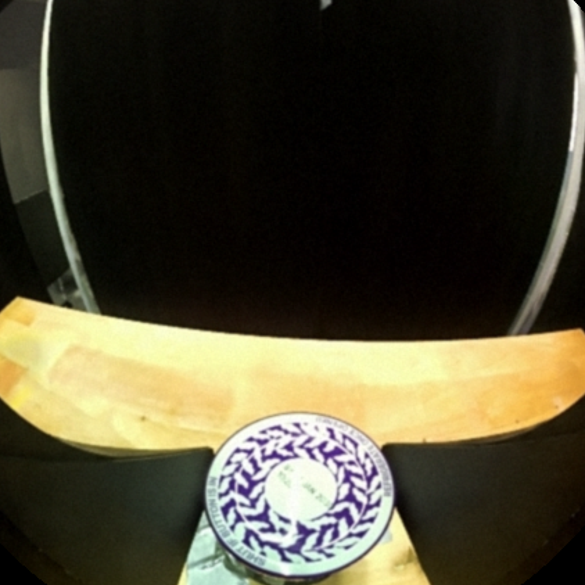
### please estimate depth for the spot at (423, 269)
22.5 inches

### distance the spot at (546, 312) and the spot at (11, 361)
42.4 inches

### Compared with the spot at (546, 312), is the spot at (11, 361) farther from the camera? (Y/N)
N

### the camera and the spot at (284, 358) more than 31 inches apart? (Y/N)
N

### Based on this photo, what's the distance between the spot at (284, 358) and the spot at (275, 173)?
12.2 inches

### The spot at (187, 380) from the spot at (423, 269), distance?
20.8 inches

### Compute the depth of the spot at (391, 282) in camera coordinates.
23.9 inches

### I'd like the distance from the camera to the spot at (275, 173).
17.5 inches

